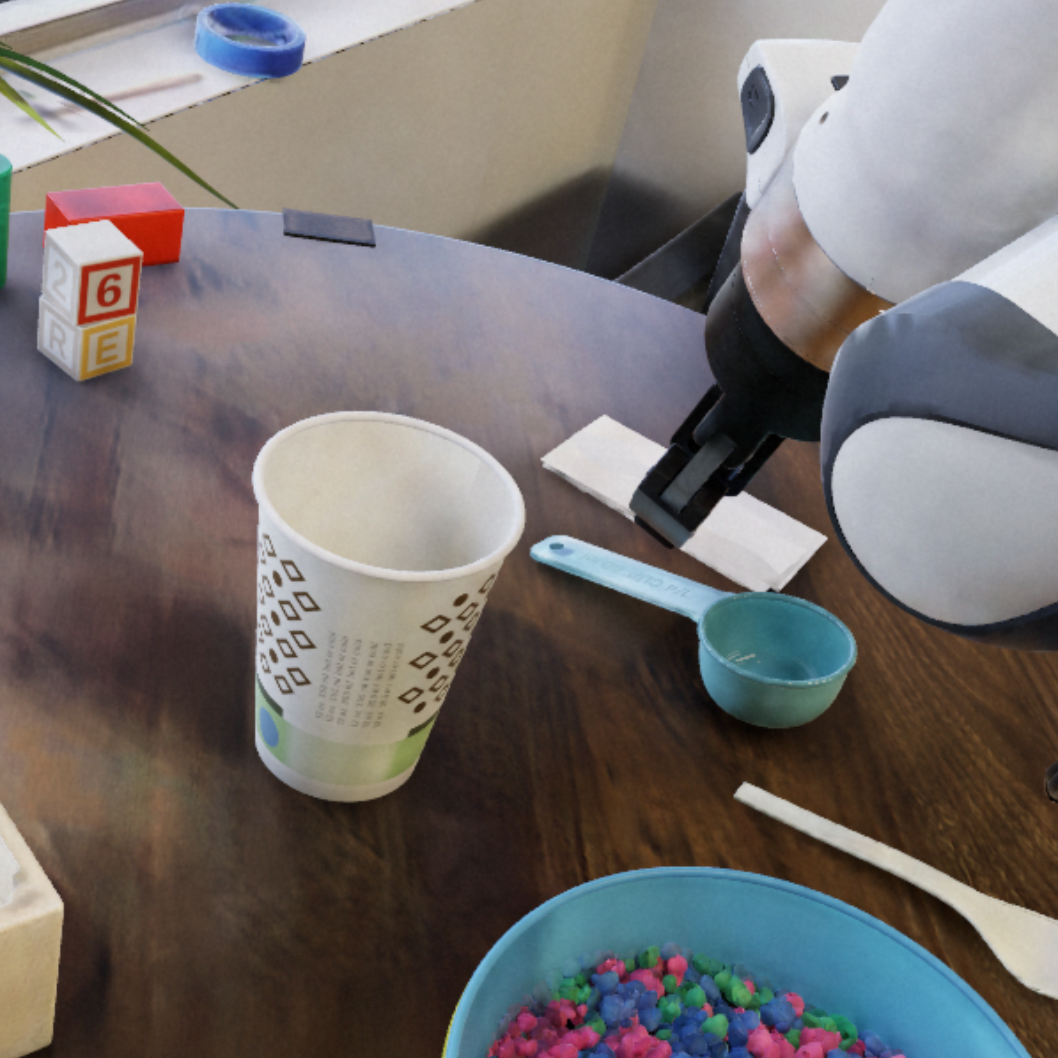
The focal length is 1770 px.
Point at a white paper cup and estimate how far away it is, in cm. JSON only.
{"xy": [420, 505], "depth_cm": 61.6}
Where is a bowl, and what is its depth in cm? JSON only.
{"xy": [814, 927], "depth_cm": 53.1}
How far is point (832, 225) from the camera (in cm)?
54.3
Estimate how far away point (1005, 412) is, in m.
0.419
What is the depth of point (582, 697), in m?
0.684
